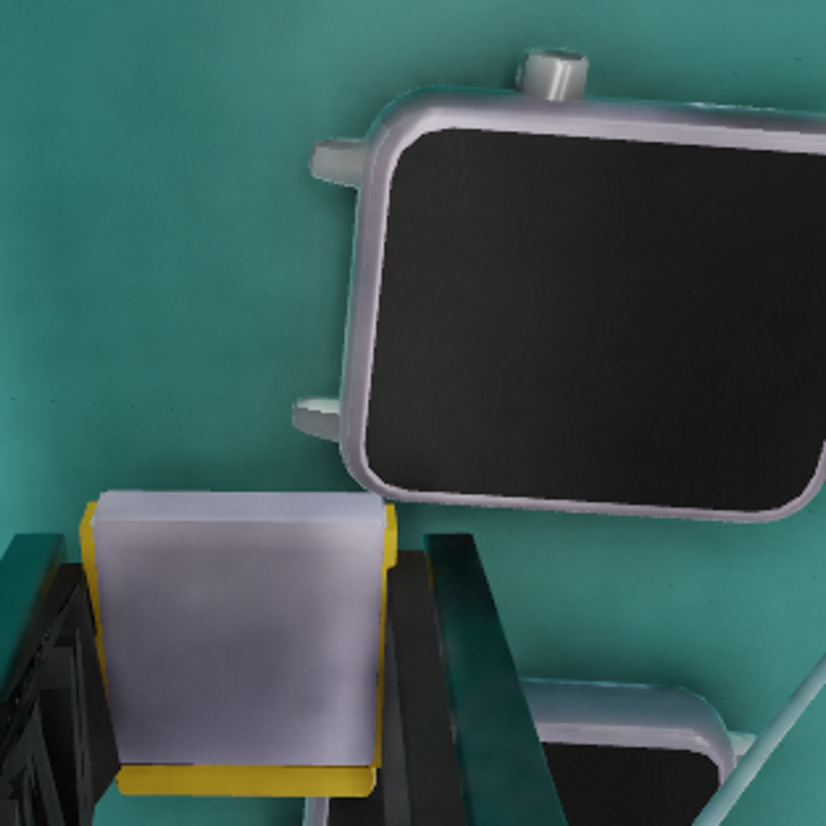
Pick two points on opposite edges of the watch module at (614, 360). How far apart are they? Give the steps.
True span ≈ 3.9 cm
Endpoints: (604, 512), (633, 100)
Span in the image = √((633 - 604)² + (512 - 100)²) = 413 px
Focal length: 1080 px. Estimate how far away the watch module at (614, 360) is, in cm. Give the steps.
Depth = focal length · true span / span in the image = 1080 · 3.9 / 413 = 10.2 cm
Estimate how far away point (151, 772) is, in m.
0.090
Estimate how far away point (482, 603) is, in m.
0.076
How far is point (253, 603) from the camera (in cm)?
8.2
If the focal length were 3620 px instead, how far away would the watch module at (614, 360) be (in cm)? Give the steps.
Depth = focal length · true span / span in the image = 3620 · 3.9 / 413 = 34.2 cm
